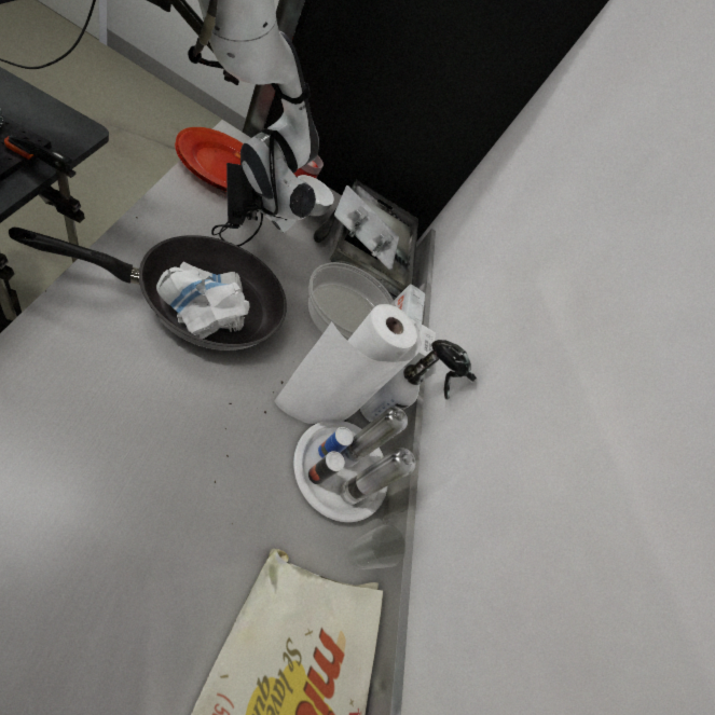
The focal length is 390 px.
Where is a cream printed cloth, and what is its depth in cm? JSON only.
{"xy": [288, 709], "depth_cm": 60.2}
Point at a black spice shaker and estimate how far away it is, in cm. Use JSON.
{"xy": [316, 475], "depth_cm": 78.3}
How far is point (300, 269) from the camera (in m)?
1.112
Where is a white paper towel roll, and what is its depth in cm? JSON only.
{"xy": [348, 376], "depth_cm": 71.9}
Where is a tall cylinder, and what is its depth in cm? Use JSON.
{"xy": [387, 430], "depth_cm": 72.2}
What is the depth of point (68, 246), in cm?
70.9
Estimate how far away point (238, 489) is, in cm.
73.1
